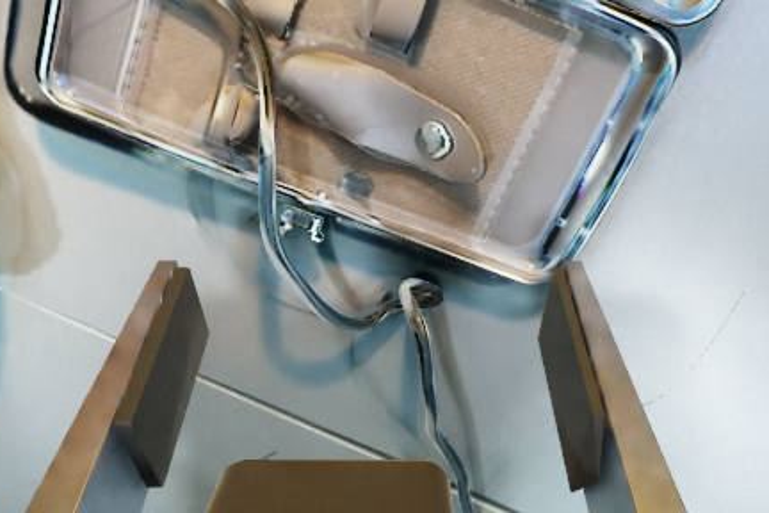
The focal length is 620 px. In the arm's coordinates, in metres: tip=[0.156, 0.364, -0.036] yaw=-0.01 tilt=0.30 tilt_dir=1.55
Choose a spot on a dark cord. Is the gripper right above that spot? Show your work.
Dark cord: at (242, 11)
Where the gripper would land: (376, 228)
Offset right in the picture ≈ -0.034 m
Offset up in the picture ≈ 0.061 m
Picture right, in the arm's axes = (cos(yaw), sin(yaw)) = (cos(-0.01), sin(-0.01)) = (1.000, -0.010)
Picture up, in the arm's axes = (-sin(yaw), cos(yaw)) = (0.010, 1.000)
Move = offset right × picture right + offset up × picture up = -0.034 × (1.000, -0.010) + 0.061 × (0.010, 1.000) = (-0.033, 0.061) m
Target = tip + move = (0.156, 0.364) + (-0.033, 0.061) = (0.123, 0.425) m
Length of the move = √((-0.033)² + 0.061²) = 0.069 m
Lined up (within 0.02 m)? 0.069 ≥ 0.02, so no
